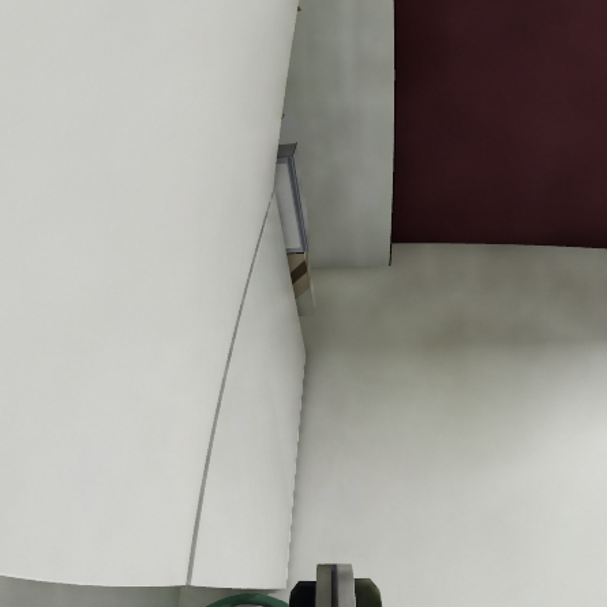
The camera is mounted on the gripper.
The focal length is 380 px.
Is the cabinet door seen at (224, 527) still farther away than 60 centimetres along the line the tool tip is pointing? Reply YES or NO.
=> NO
How far must the end effector move forward until its tips are level with the spot at (63, 164)?
=> 1.8 centimetres
Which of the spot at (168, 135) and the spot at (75, 318) has the smaller distance to the fingertips?
=> the spot at (75, 318)
What's the planar correction from the current tool axis to the spot at (63, 164)?
=> 8.0 centimetres left; 12.4 centimetres up
How much do the fingers need to go left or right to get in line with the cabinet door seen at (224, 527)?
=> 13.9 centimetres left
